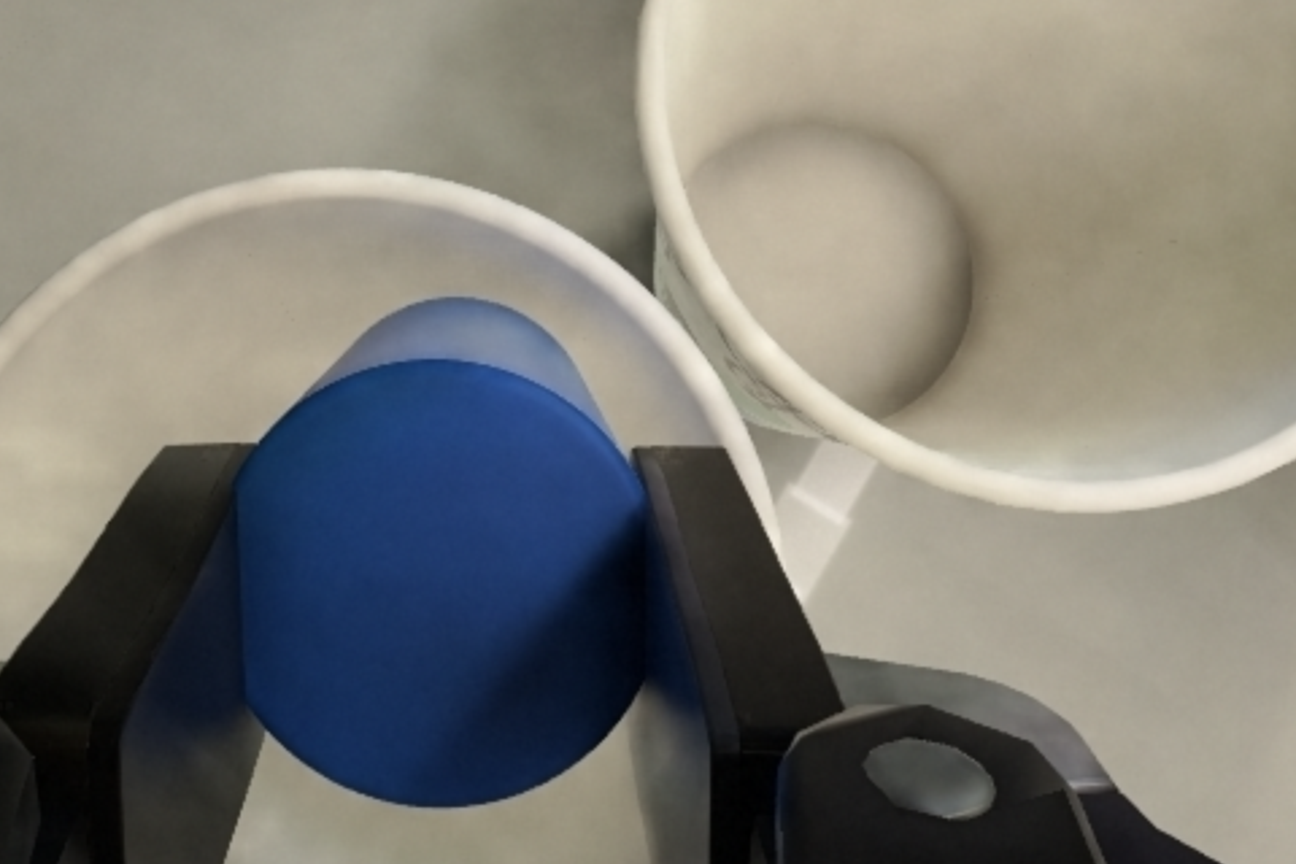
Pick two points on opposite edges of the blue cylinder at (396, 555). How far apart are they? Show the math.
Actual size: about 2.6 cm
Opposite edges: (240, 565), (645, 540)
Apparent size = sqrt((645 - 240)^2 + (565 - 540)^2) = 406 px
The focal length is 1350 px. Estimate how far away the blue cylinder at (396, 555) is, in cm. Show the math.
Depth = focal length * actual size / apparent size = 1350 * 2.6 / 406 = 8.6 cm
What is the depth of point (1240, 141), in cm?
17.4
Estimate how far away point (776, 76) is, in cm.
22.8
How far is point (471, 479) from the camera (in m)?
0.086
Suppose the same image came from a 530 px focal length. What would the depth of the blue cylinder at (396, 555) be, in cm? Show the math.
Depth = focal length * actual size / apparent size = 530 * 2.6 / 406 = 3.4 cm
